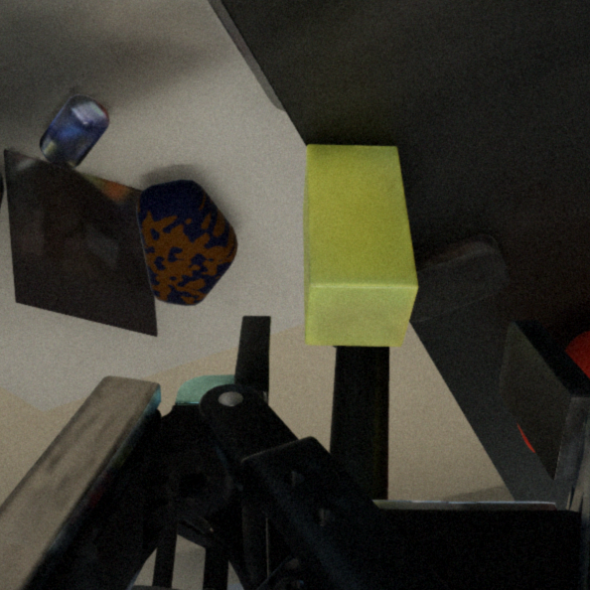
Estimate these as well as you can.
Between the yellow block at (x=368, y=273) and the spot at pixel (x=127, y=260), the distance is 46.2 inches.
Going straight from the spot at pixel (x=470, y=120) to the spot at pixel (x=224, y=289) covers 47.0 inches.
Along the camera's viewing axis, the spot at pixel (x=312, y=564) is 3.3 inches out.
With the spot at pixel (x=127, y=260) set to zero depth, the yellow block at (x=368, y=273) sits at -44.1 inches.
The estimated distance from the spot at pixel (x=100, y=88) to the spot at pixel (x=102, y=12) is 4.9 inches.
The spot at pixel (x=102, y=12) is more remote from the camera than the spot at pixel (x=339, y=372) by 26.4 inches.
